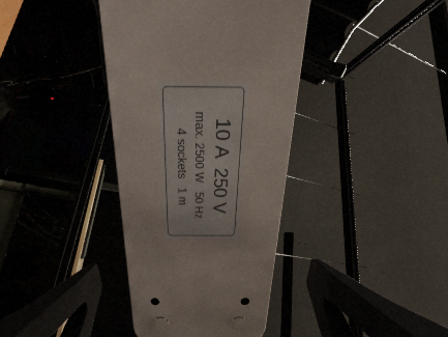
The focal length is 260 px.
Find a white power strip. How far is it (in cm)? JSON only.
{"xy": [181, 94], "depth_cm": 9.4}
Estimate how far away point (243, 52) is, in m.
0.09
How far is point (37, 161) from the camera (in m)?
1.61
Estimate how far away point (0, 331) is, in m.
0.07
